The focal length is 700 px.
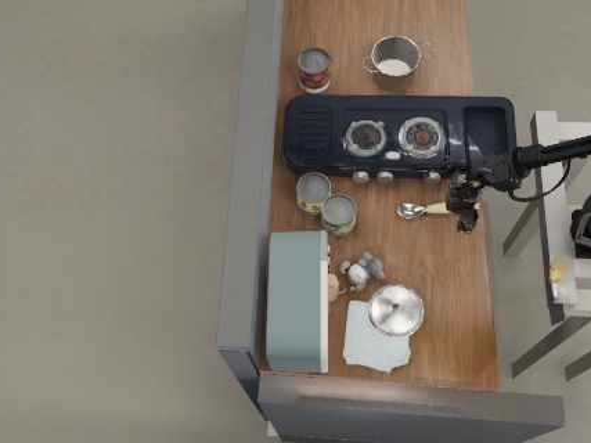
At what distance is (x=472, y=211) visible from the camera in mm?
1194

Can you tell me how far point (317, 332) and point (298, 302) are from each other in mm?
57

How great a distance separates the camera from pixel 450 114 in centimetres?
134.3

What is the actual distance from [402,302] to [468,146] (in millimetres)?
340

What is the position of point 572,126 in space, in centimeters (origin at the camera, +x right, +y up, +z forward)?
(55.4, 19.0, 141.5)

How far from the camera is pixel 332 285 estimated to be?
114.7cm

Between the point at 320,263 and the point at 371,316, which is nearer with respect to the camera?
the point at 320,263

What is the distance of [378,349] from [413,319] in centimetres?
8.1

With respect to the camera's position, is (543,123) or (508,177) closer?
(508,177)

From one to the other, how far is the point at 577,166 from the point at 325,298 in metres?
0.726

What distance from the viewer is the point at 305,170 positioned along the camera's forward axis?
1336 millimetres

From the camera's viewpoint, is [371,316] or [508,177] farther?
[371,316]

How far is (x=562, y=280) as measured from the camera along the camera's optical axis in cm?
125.2

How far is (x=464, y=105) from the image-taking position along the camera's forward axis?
1.347m

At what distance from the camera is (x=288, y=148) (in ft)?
4.360

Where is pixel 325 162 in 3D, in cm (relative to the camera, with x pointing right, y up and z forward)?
(5.7, 11.1, 131.4)

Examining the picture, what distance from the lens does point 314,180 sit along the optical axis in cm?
130.3

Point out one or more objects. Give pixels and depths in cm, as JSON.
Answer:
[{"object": "light blue cloth", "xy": [361, 344], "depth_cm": 122.1}, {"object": "spoon", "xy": [408, 211], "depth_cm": 131.7}, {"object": "teal toy microwave", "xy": [289, 308], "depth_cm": 109.9}, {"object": "red tomato soup can", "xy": [314, 87], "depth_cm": 140.1}, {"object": "grey plush mouse", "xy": [373, 265], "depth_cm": 125.0}, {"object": "silver metal pot", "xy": [395, 67], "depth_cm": 144.4}]
